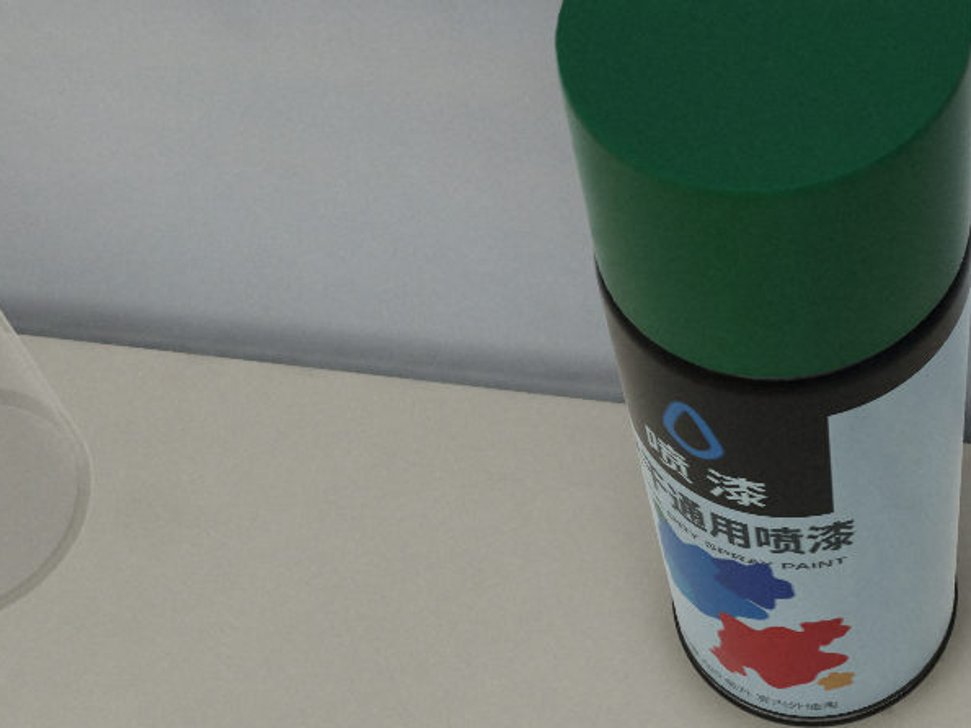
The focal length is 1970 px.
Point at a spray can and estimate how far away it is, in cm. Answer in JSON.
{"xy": [826, 625], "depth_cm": 39.8}
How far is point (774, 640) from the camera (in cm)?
40.6
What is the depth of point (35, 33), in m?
0.418
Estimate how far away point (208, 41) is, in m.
0.409
